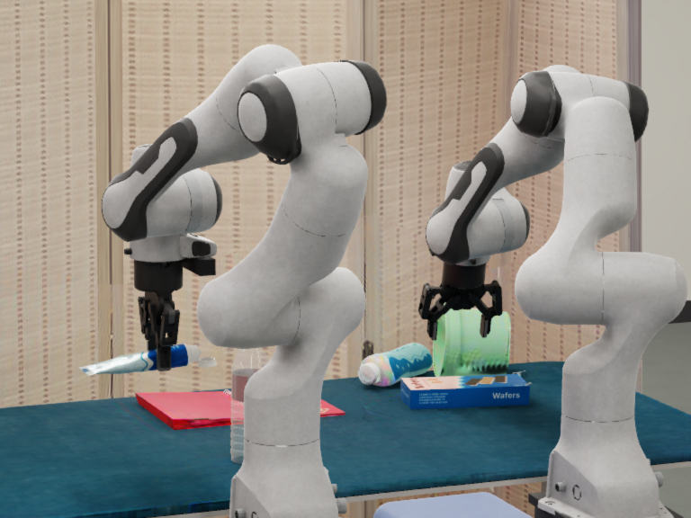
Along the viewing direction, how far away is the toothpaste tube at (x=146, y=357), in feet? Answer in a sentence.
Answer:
The distance from the camera to the toothpaste tube at (x=146, y=357) is 13ft.
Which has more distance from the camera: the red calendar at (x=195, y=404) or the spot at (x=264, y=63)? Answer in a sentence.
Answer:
Looking at the spot at (x=264, y=63) and the red calendar at (x=195, y=404), the one further back is the red calendar at (x=195, y=404).
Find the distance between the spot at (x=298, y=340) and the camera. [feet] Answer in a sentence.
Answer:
Judging by eye, the spot at (x=298, y=340) is 12ft from the camera.
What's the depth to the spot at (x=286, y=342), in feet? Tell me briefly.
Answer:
The spot at (x=286, y=342) appears at a camera distance of 12ft.
